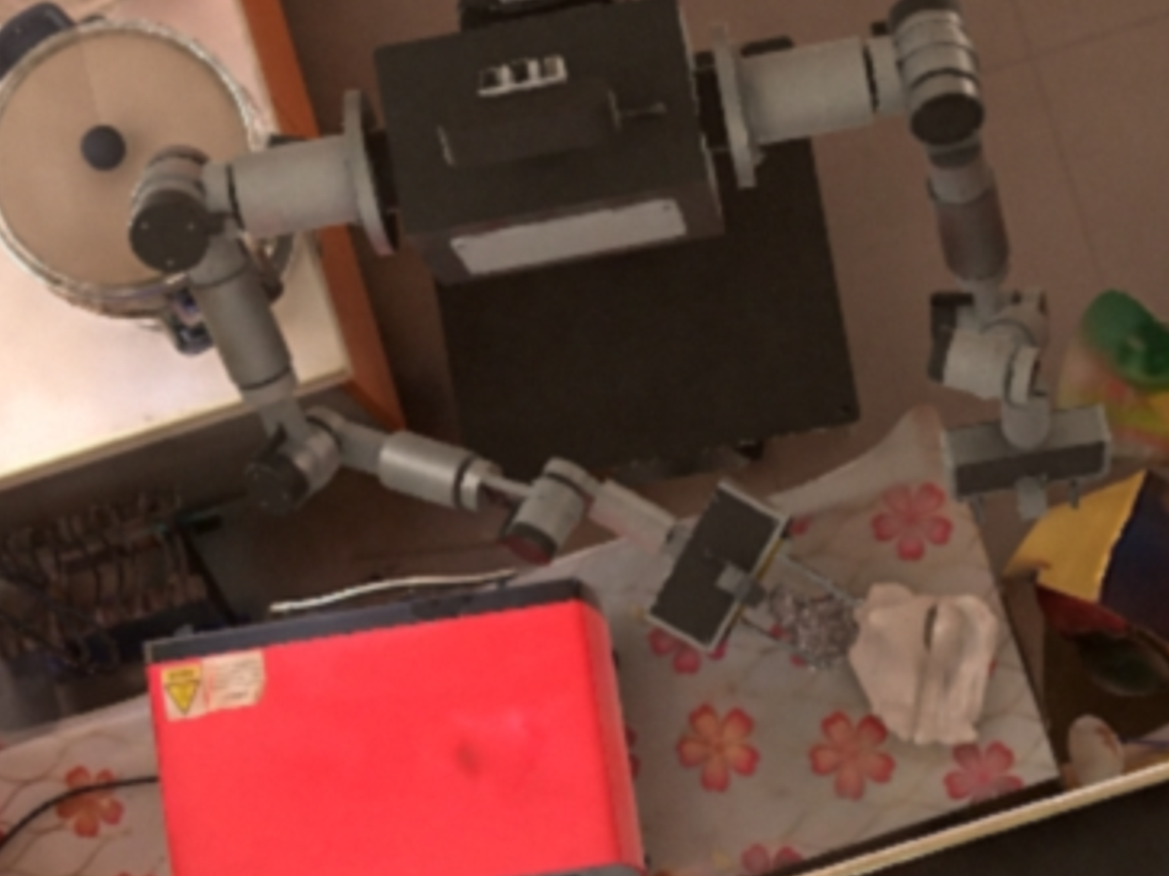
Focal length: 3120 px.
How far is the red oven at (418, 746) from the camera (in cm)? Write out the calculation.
Actual size ~ 47.3 cm
Edge pixels: (161, 784), (621, 717)
Size in pixels = sqrt((621 - 161)**2 + (784 - 717)**2) = 465 px
Depth = focal length * actual size / size in pixels = 3120 * 47.3 / 465 = 317.4 cm
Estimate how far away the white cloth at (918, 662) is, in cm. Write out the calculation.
Actual size ~ 16.2 cm
Edge pixels: (906, 740), (930, 595)
Size in pixels = sqrt((930 - 906)**2 + (740 - 595)**2) = 147 px
Depth = focal length * actual size / size in pixels = 3120 * 16.2 / 147 = 343.8 cm
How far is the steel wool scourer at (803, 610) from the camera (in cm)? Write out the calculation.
Actual size ~ 9.9 cm
Edge pixels: (774, 589), (852, 646)
Size in pixels = sqrt((852 - 774)**2 + (646 - 589)**2) = 97 px
Depth = focal length * actual size / size in pixels = 3120 * 9.9 / 97 = 318.4 cm
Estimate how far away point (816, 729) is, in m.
3.497
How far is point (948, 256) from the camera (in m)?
3.077
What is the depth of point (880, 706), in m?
3.469
